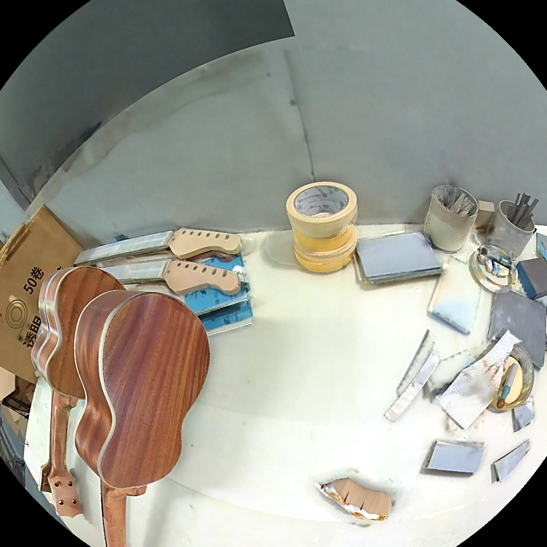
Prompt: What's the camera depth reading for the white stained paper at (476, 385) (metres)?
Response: Around 0.165 metres.

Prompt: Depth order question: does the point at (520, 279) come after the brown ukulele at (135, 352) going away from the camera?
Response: Yes.

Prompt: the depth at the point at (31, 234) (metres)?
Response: Around 0.413 metres.

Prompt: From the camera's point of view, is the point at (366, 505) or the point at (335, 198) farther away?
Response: The point at (335, 198).

